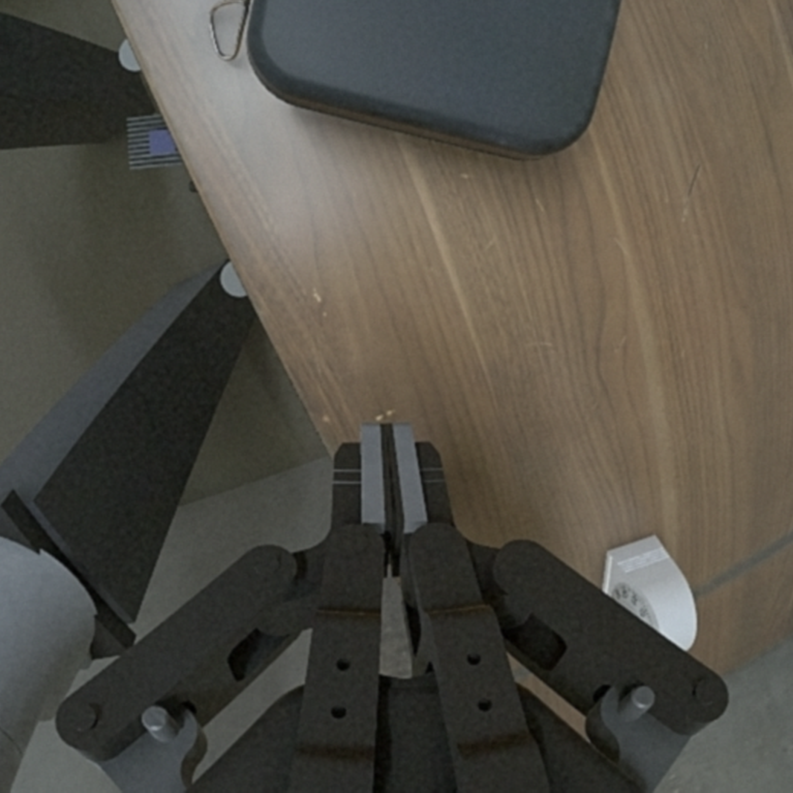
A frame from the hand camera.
Pixel (75,508) closer than 0.2 metres to the fingertips?
Answer:
no
